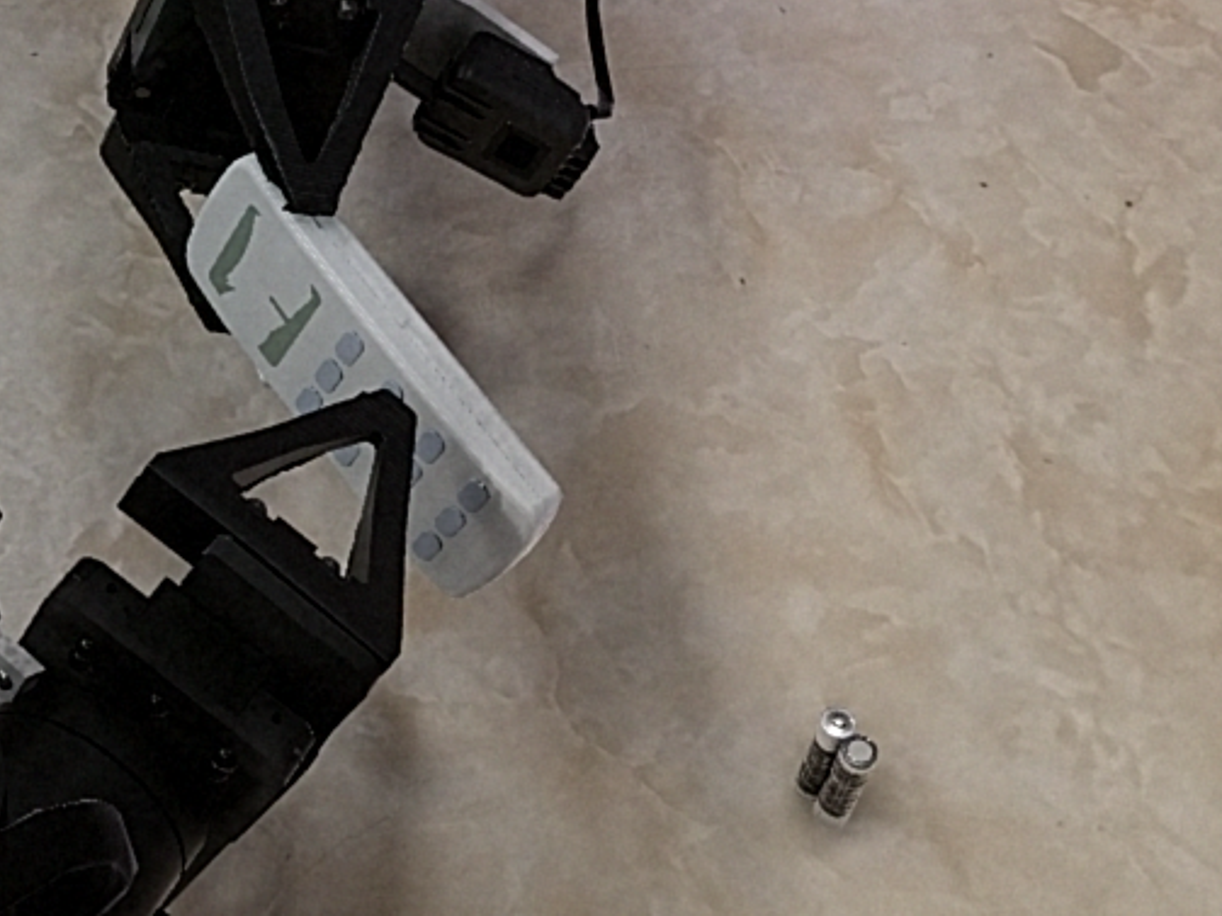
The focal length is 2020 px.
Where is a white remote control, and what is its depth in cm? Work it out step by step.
Location: (326, 278)
Endpoints: (214, 188), (517, 563)
Size in the image = sqrt((517 - 214)^2 + (563 - 188)^2) = 482 px
True size ≈ 13.2 cm
Distance from the camera = focal length * true size / size in the image = 2020 * 13.2 / 482 = 55.3 cm
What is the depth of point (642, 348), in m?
0.705
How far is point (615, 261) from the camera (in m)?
0.728
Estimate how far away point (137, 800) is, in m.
0.436
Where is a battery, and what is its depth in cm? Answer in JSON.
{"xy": [856, 764], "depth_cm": 56.4}
